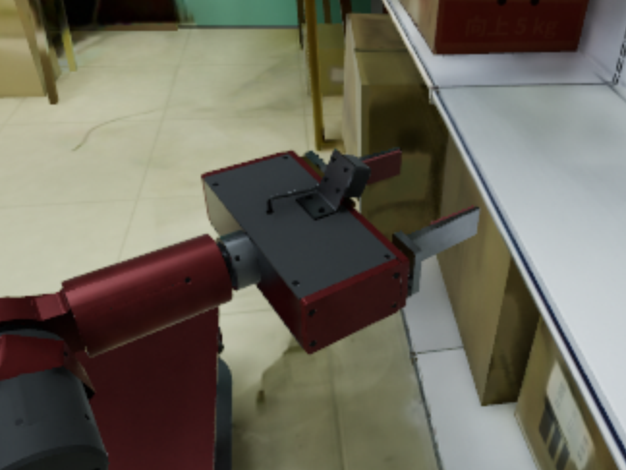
Of the two, point column 53, row 240 and point column 87, row 149, which one is farther back? -> point column 87, row 149
Of the two, point column 427, row 111 and point column 91, row 178, which one is farther back? -> point column 91, row 178
Of the two, point column 375, row 120 and point column 379, row 287, which one is farther back? -> point column 375, row 120
how far is it point column 91, row 178 to point column 87, row 149
(Unit: centimetres) Round it. -> 19
